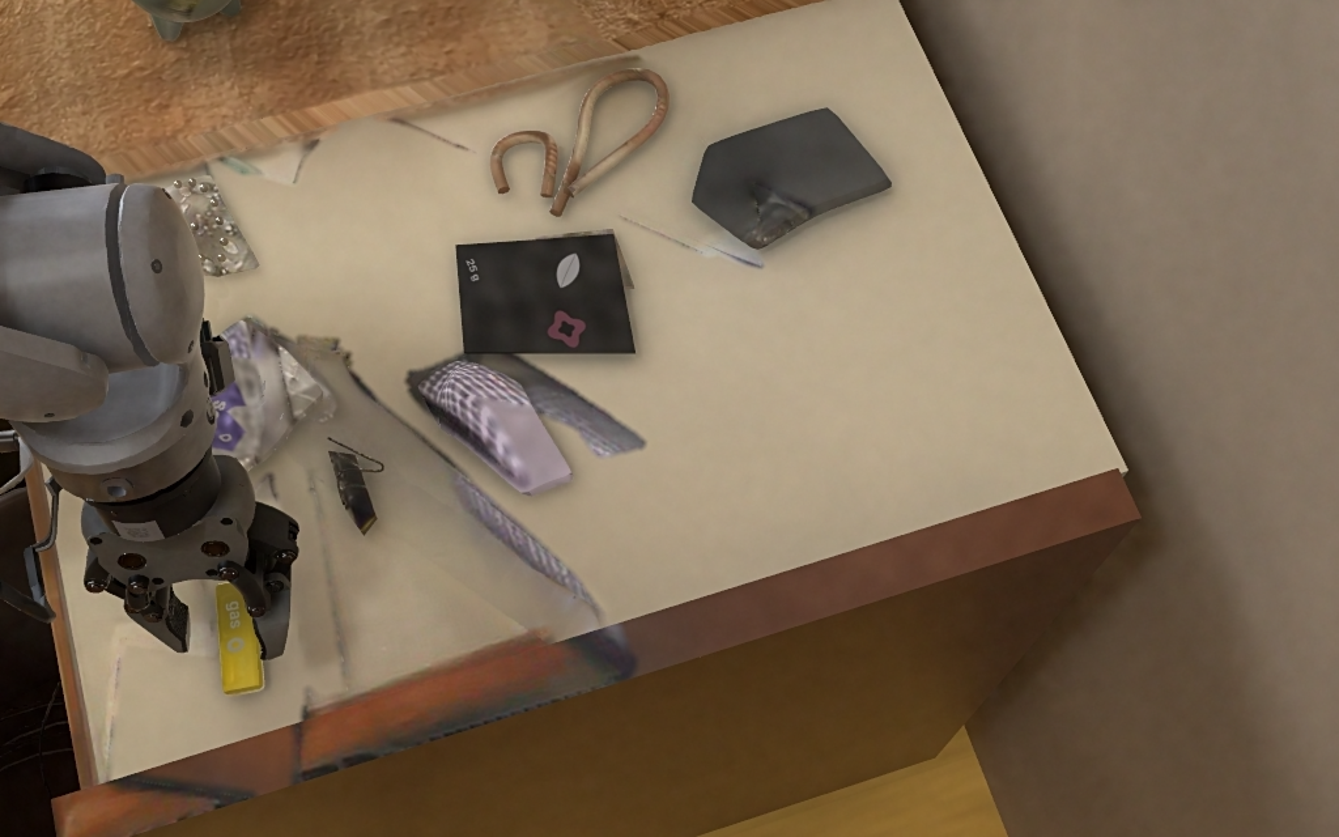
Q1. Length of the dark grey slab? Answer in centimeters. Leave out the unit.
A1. 11

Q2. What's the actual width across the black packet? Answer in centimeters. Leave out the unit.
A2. 10

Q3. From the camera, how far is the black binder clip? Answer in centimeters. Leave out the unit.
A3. 84

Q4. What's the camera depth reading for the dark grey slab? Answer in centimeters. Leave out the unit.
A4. 91

